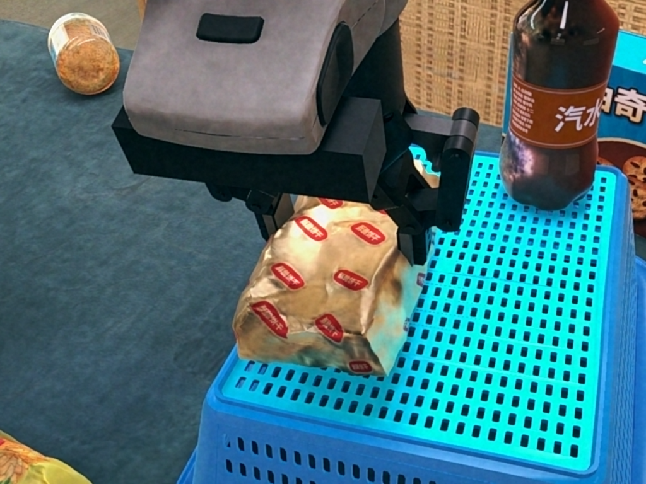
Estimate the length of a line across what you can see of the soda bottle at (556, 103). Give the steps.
Physical span ≈ 5.2 cm
Endpoints: (511, 99), (601, 108)
Apparent span = √((601 - 511)² + (108 - 99)²) = 90 px
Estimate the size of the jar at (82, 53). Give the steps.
Physical span ≈ 8.8 cm
Endpoints: (66, 21), (101, 91)
Apparent span = √((101 - 66)² + (91 - 21)²) = 78 px
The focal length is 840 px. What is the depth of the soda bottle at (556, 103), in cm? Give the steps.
Depth = focal length · physical span / apparent span = 840 · 5.2 / 90 = 48.5 cm
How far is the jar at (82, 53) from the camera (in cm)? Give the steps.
Depth = focal length · physical span / apparent span = 840 · 8.8 / 78 = 94.8 cm
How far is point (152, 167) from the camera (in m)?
0.303
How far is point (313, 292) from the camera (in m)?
0.406
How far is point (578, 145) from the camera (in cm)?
50.0
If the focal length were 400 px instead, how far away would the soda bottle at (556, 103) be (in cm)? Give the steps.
Depth = focal length · physical span / apparent span = 400 · 5.2 / 90 = 23.1 cm
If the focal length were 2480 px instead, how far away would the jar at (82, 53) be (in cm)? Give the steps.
Depth = focal length · physical span / apparent span = 2480 · 8.8 / 78 = 279.8 cm
